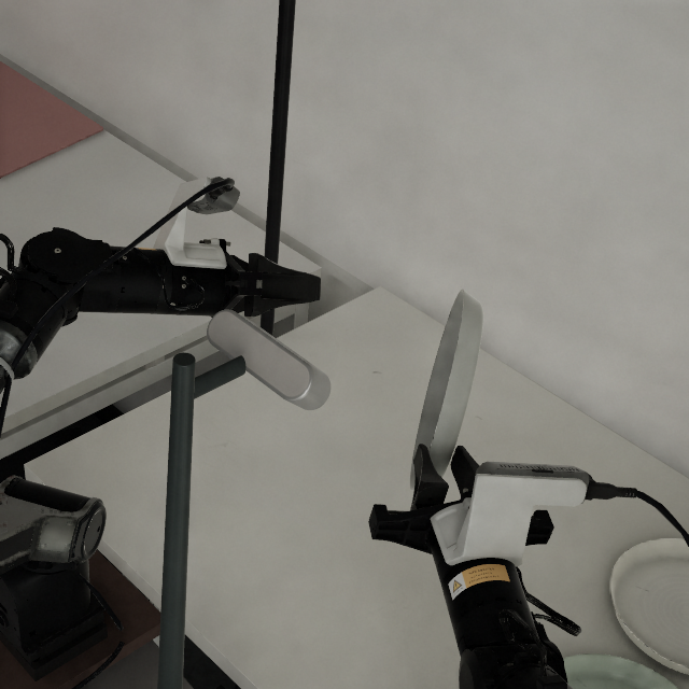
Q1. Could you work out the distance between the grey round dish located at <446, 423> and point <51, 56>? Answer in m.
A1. 1.5 m

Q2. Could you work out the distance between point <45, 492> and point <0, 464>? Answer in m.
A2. 1.3 m

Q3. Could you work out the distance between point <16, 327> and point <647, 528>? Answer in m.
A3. 0.8 m

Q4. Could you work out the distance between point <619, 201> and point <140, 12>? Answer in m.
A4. 0.9 m

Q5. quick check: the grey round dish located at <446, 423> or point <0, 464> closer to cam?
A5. the grey round dish located at <446, 423>

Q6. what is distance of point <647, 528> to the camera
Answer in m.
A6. 1.3 m

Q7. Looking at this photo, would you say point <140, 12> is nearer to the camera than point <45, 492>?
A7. no

